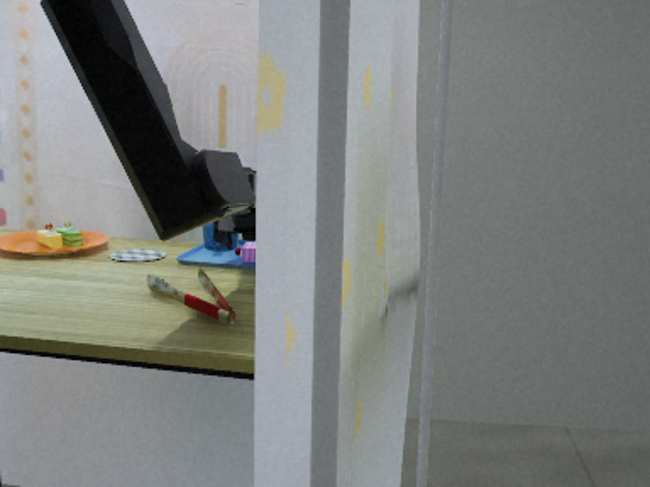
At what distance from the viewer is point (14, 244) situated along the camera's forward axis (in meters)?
1.539

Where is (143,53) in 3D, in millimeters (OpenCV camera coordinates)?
(-233, -243, 973)

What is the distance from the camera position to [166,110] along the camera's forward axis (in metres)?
0.974

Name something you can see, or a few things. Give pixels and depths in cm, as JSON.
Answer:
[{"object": "orange round plate", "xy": [26, 246], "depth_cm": 153.9}, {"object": "blue tray", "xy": [192, 257], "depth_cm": 147.9}, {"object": "plaid round coaster", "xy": [143, 252], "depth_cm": 150.9}]

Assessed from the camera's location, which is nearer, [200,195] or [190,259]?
[200,195]

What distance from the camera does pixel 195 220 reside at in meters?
0.992

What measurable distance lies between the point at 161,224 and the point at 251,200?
0.163m

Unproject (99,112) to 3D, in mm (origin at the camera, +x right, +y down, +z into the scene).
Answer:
(-287, -166, 967)

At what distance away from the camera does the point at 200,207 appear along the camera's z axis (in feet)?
3.194

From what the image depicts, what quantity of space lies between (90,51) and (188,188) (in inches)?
8.01

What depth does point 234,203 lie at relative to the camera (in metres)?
1.031

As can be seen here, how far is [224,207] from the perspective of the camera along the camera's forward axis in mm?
1013

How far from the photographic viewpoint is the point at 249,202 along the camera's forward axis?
1.101 meters

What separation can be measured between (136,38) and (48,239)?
0.668 meters

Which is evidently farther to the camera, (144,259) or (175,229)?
(144,259)

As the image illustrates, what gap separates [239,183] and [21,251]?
1.908ft

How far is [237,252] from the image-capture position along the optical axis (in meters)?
1.471
